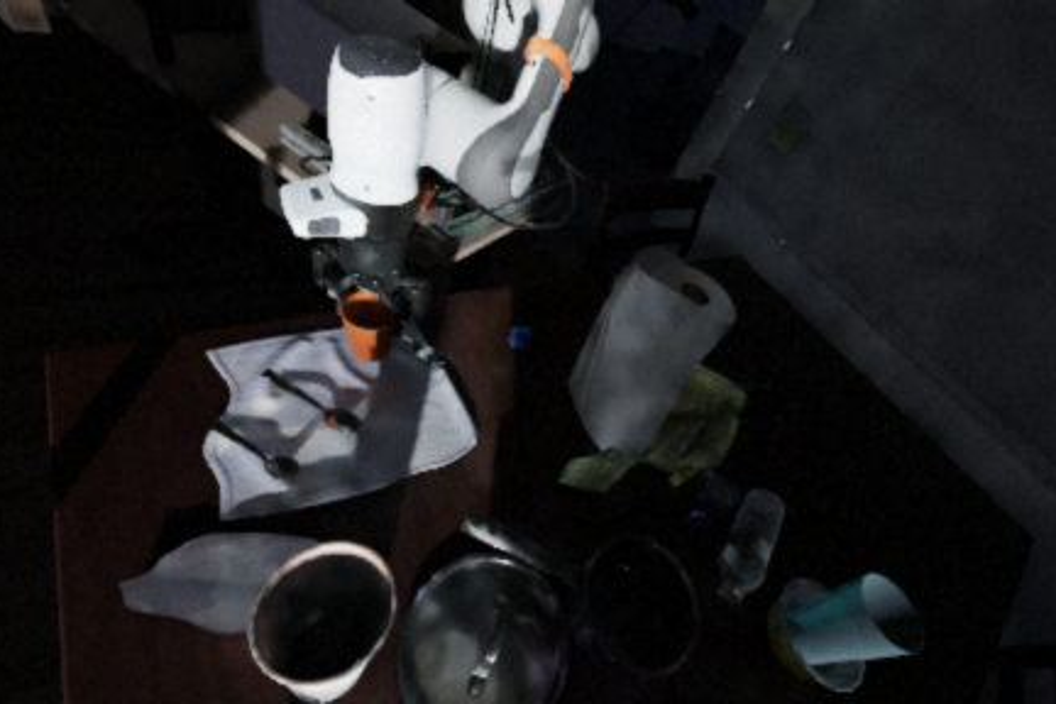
From the image, estimate how long the white paper towel roll near x=634, y=365 really is.
A: 159 millimetres B: 313 millimetres
Answer: B: 313 millimetres
